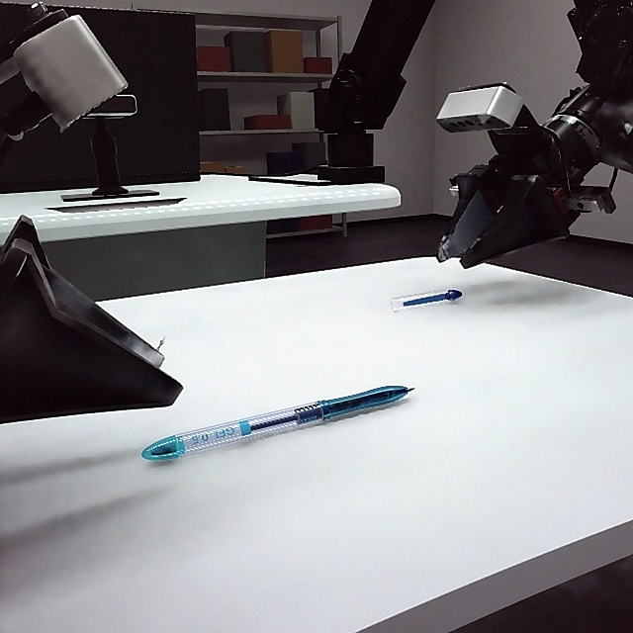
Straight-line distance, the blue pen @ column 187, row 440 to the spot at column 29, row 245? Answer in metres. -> 0.109 meters
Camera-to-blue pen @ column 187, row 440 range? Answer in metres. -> 0.247 meters
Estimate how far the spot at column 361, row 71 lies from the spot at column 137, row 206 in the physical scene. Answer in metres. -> 0.309 meters
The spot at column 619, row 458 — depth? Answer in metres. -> 0.236 meters
